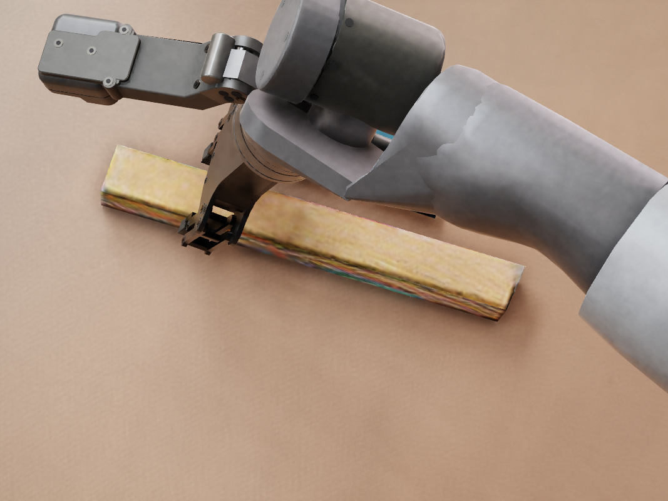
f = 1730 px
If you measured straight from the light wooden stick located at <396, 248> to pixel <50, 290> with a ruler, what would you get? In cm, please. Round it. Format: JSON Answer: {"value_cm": 22}
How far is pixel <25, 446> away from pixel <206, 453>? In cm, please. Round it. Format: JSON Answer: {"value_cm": 11}
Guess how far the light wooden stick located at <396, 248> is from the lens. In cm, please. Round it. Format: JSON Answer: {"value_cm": 108}
